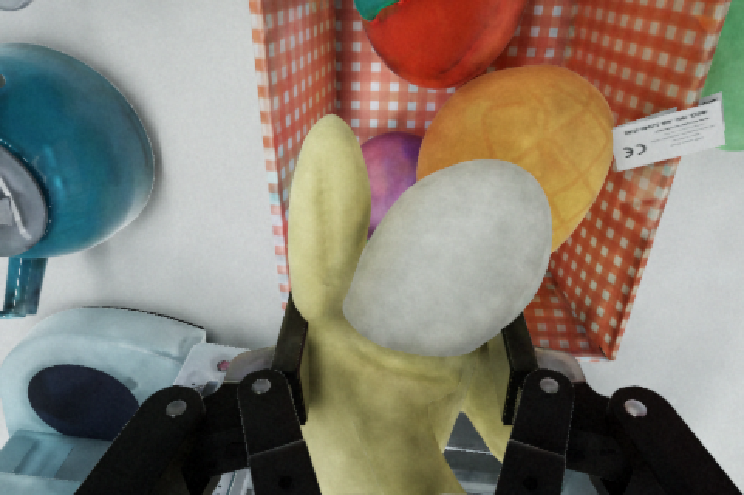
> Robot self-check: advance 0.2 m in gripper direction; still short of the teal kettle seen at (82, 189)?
no
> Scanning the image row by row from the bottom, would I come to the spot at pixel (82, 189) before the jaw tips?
No.
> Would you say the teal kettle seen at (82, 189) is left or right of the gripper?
It's left for the teal kettle seen at (82, 189).
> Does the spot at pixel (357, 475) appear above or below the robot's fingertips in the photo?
The spot at pixel (357, 475) appears below the robot's fingertips in the photo.
